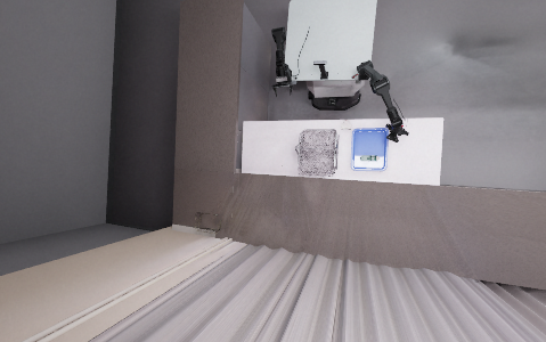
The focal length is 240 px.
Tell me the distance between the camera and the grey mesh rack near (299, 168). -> Roughly 181 centimetres.
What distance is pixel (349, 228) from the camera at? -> Depth: 176 centimetres.
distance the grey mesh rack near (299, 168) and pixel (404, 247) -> Best guess: 93 centimetres.
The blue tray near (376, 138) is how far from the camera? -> It's about 179 centimetres away.
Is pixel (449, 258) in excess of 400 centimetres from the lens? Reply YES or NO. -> NO.
